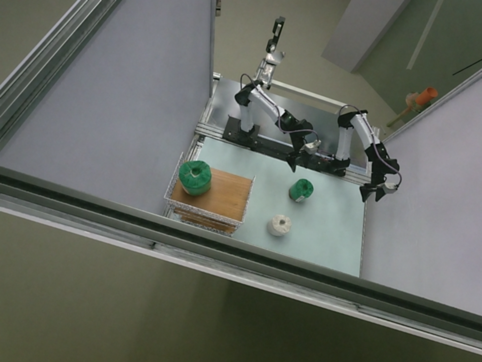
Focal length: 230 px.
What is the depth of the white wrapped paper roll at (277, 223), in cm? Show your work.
Physical size ~ 11.1 cm
Edges: (272, 218), (287, 233)
Size in the image = sqrt((287 - 272)**2 + (233 - 218)**2) = 21 px
Distance = focal length * physical size / size in the image = 230 * 11.1 / 21 = 121.6 cm
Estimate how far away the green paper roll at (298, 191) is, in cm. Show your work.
Physical size ~ 15.7 cm
Edges: (290, 199), (311, 182)
Size in the image = sqrt((311 - 290)**2 + (199 - 182)**2) = 27 px
Distance = focal length * physical size / size in the image = 230 * 15.7 / 27 = 133.7 cm
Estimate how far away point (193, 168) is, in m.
0.807
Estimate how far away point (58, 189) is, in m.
0.268
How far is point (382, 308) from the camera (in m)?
0.272
